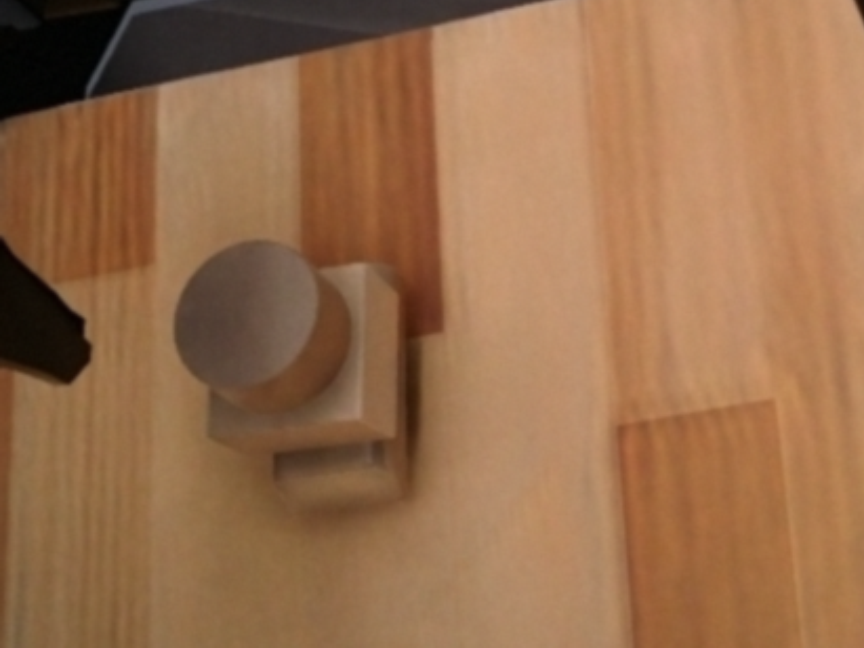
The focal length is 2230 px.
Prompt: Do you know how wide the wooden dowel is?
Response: My estimate is 3.0 cm.

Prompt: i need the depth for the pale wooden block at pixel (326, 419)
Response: Somewhere near 38.1 cm.

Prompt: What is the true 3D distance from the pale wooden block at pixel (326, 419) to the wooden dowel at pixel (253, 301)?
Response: Approximately 2.4 cm.

